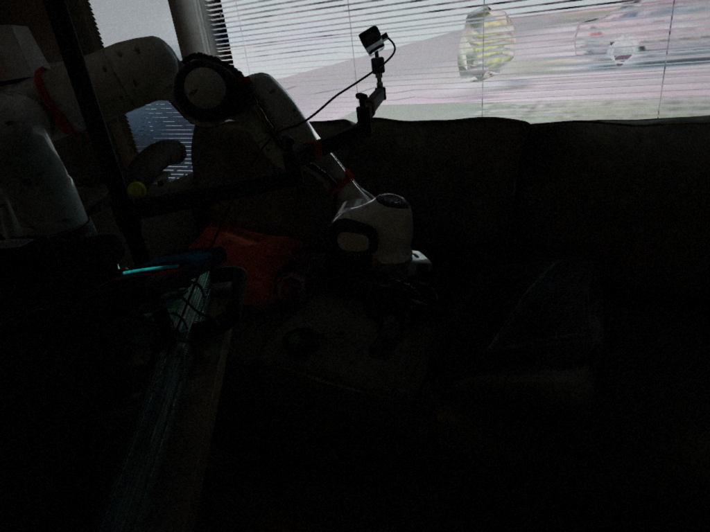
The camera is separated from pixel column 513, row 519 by 1.124 m.
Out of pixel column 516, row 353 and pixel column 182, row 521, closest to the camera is pixel column 182, row 521.
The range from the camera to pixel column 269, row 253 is 1.535 m.
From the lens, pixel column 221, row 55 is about 2.162 m away.
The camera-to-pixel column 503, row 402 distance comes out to 1.003 m.
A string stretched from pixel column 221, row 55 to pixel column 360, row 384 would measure 1.697 m.
